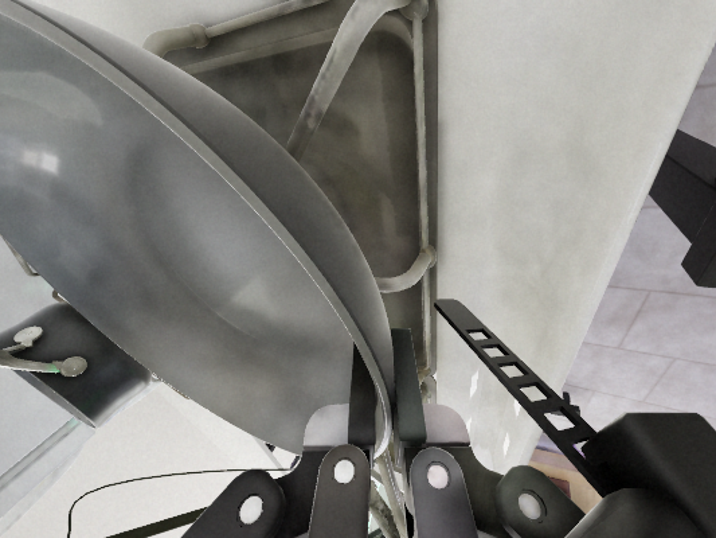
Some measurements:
Compared with the grate seen at (x=367, y=14), the spot at (x=538, y=297) is farther from the lens by 51 mm.
The depth of the spot at (x=206, y=280) is 174 mm.
Looking through the camera, the spot at (x=332, y=427) is about 75 mm away.
Comparing how far the spot at (x=715, y=389) and the spot at (x=552, y=58) are from the camera, the nearer is the spot at (x=552, y=58).
The spot at (x=552, y=58) and the grate seen at (x=367, y=14) sit about 59 mm from each other.
The picture puts the spot at (x=648, y=4) at a depth of 66 mm.
In this image, the depth of the spot at (x=42, y=299) is roughly 540 mm.
